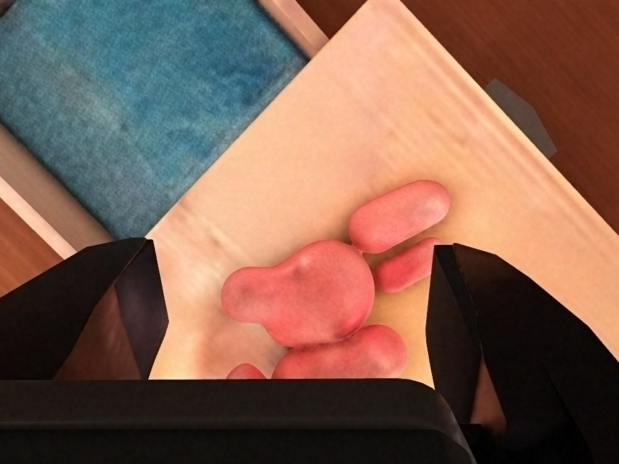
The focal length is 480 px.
The Euclidean distance from the pink plush toy at (313,290) to pixel (258,104) measures 97 mm.
Seen from the camera, pixel (258,104) lies at a depth of 193 mm.
From the look of it, the pink plush toy at (313,290) is 125 mm from the camera.
Of pixel (414,310) and pixel (24,70), the one sitting further away is pixel (24,70).
